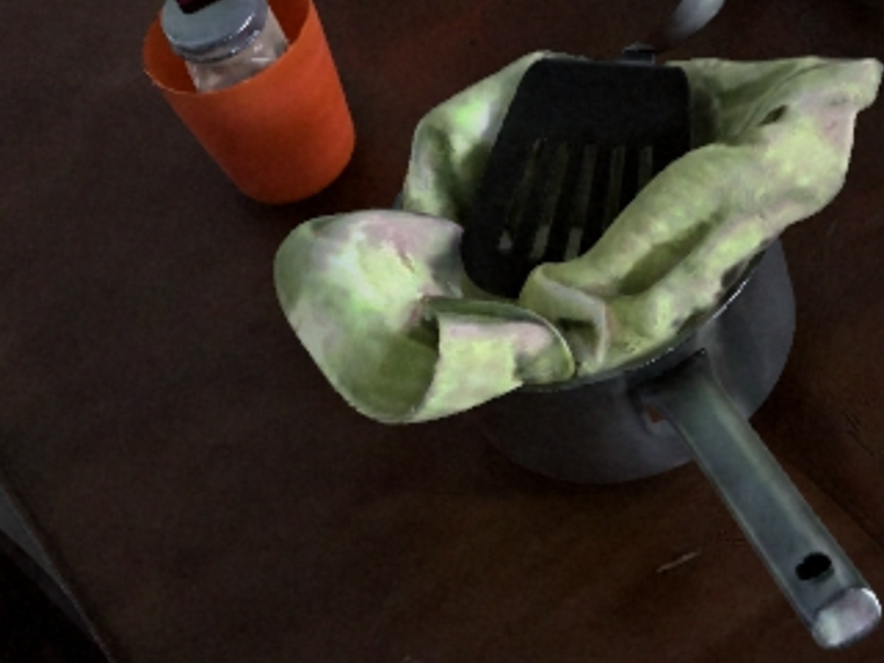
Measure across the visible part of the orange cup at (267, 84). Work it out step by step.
Real size ≈ 6.7 cm
Edge pixels: (189, 129), (328, 50)
Apparent size = √((328 - 189)² + (129 - 50)²) = 160 px
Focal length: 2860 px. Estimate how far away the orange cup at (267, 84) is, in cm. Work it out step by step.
Depth = focal length · real size / apparent size = 2860 · 6.7 / 160 = 119.8 cm
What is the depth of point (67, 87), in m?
1.343
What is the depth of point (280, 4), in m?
1.227
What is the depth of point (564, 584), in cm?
104.6
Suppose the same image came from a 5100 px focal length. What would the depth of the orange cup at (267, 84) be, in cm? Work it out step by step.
Depth = focal length · real size / apparent size = 5100 · 6.7 / 160 = 213.6 cm
